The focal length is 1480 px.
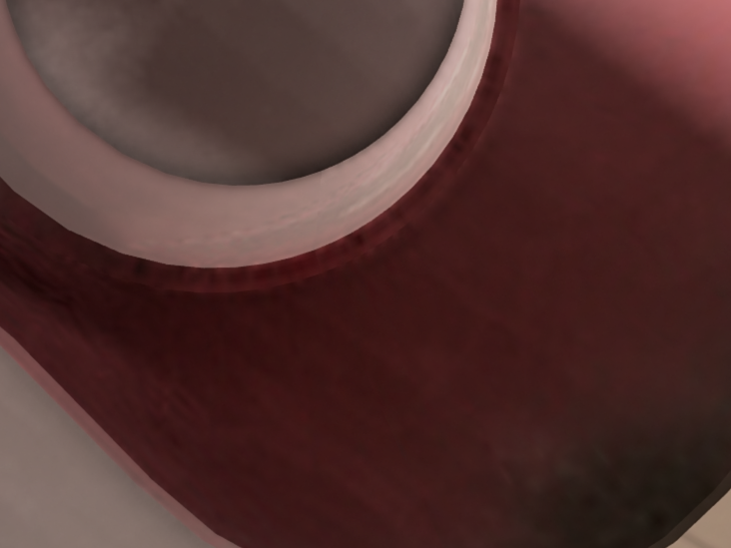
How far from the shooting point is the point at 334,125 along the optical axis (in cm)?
13.8

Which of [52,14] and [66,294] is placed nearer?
[66,294]

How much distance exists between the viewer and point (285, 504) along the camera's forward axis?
0.12 meters

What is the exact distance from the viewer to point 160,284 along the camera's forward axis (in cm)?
11.2

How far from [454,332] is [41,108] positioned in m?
0.04

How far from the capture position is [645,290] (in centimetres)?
11.2

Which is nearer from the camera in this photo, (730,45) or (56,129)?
(730,45)

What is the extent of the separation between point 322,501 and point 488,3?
41 millimetres

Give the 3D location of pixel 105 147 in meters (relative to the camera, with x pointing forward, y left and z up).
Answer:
(0.136, 0.024, 0.012)

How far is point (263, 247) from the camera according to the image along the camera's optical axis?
0.12 meters

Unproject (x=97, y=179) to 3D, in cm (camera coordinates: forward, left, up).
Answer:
(12.7, 2.3, 0.8)

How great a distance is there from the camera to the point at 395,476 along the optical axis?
116mm

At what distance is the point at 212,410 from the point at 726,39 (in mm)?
47

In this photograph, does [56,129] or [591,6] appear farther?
[56,129]

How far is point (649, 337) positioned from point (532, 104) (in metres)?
0.02

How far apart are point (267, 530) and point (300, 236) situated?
0.02m

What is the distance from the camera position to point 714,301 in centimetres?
11.2

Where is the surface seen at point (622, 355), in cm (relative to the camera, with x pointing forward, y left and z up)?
(11.3, -2.0, -0.6)

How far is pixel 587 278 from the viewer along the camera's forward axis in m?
0.11

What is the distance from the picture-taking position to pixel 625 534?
4.63 inches

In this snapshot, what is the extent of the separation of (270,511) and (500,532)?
18 millimetres
